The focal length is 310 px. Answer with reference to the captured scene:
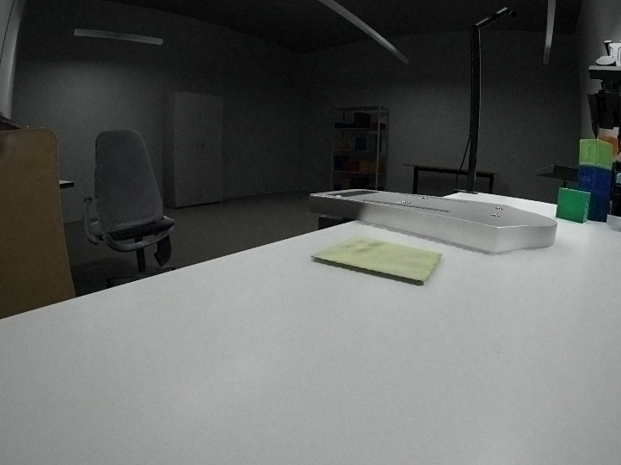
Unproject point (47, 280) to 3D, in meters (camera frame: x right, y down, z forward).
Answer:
(-0.390, 0.069, 0.336)

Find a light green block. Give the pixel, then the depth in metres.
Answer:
(588, 147), 0.410 metres

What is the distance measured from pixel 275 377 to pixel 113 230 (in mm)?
1456

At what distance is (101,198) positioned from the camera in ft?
3.584

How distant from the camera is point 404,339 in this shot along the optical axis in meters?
0.103

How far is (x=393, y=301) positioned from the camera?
0.442 feet

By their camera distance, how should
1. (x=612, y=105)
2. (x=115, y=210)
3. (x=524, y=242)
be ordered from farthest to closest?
(x=115, y=210)
(x=612, y=105)
(x=524, y=242)

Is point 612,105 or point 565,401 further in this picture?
point 612,105

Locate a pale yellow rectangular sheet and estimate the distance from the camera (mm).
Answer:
(368, 252), 200 mm

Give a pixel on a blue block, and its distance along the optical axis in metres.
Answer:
(596, 179), 0.397 metres

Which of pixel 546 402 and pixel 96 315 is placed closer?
pixel 546 402

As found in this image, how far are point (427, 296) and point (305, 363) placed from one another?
7.6cm

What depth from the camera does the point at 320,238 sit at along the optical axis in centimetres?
24.4

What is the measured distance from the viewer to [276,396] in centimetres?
7.5

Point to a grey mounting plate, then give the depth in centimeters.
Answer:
(498, 223), 22.2 centimeters

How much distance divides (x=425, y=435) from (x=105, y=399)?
85 mm

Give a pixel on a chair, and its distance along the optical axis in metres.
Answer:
(128,162), 1.184 metres

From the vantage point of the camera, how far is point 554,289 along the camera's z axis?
0.453ft

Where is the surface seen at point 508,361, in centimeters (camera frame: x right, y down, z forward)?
(6.8, 4.4, 8.4)

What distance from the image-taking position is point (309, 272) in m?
0.169

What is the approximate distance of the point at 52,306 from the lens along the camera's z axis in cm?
10.7

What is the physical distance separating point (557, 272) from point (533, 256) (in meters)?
0.037
